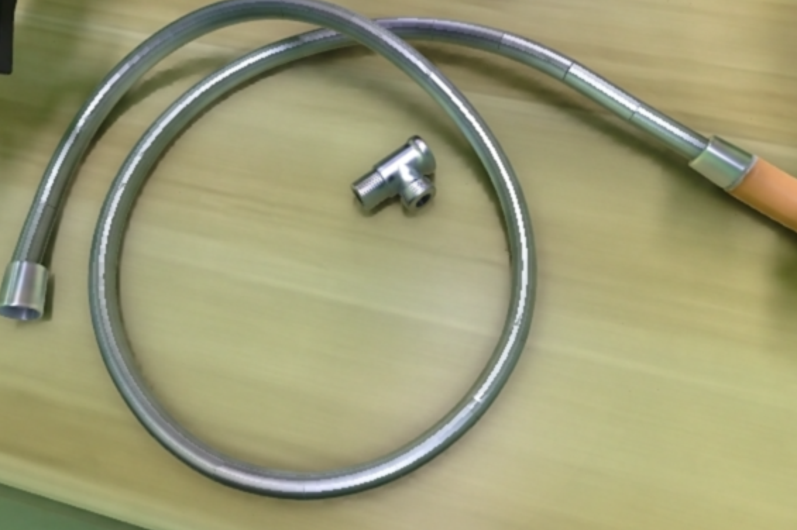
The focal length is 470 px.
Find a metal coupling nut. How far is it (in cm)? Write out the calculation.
Pixel: (718, 165)
Edges: (704, 149), (740, 173)
Size in pixels = sqrt((740 - 704)^2 + (173 - 149)^2) = 43 px
True size ≈ 2.5 cm
Distance = focal length * true size / size in pixels = 470 * 2.5 / 43 = 27.3 cm
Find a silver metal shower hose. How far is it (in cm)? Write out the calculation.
Pixel: (545, 61)
Edges: (143, 427), (477, 24)
Size in pixels = sqrt((477 - 143)^2 + (427 - 24)^2) = 523 px
True size ≈ 33.0 cm
Distance = focal length * true size / size in pixels = 470 * 33.0 / 523 = 29.7 cm
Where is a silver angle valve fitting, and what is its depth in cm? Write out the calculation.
Pixel: (378, 185)
Edges: (368, 209), (434, 159)
Size in pixels = sqrt((434 - 368)^2 + (209 - 159)^2) = 83 px
True size ≈ 5.3 cm
Distance = focal length * true size / size in pixels = 470 * 5.3 / 83 = 30.0 cm
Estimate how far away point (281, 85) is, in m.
0.35
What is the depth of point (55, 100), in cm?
35.5
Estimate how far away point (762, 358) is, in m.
0.27
